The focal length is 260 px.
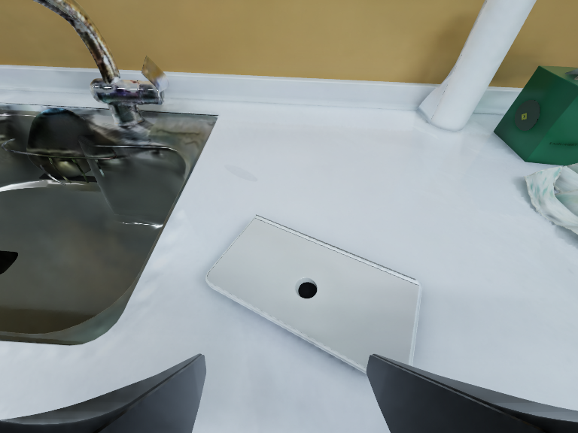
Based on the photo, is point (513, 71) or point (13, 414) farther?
point (513, 71)

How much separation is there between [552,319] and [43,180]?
3.174 feet

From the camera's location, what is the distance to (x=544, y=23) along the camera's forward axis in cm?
53.7

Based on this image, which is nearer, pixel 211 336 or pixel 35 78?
pixel 211 336

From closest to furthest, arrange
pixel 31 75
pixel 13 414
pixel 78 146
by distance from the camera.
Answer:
pixel 13 414, pixel 78 146, pixel 31 75

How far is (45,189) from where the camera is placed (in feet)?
1.985

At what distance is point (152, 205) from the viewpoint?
0.538m

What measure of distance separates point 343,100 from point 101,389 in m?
0.630

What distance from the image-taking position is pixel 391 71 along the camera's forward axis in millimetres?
582

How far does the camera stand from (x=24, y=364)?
182mm

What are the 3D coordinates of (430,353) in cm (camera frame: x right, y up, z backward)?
(11.5, -11.5, -23.0)

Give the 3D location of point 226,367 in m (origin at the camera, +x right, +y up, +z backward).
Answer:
(-0.052, -0.120, -0.201)

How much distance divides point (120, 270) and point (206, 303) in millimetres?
356

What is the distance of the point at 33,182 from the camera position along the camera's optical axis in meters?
0.603

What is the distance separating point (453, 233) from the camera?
13.32 inches

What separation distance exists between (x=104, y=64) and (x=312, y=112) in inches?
15.90

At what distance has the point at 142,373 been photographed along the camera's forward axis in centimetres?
19.0
